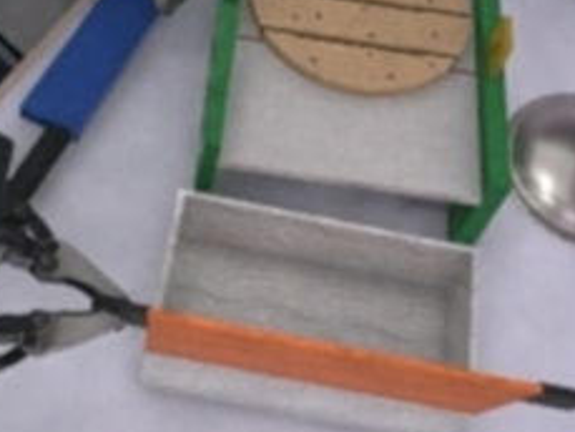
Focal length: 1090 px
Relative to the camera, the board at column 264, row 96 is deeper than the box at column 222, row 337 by 0.187 m.
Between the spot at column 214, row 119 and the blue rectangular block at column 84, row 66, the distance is 0.157 m.
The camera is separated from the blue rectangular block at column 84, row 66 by 0.832 m.
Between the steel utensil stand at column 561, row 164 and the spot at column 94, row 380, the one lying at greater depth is the steel utensil stand at column 561, row 164.
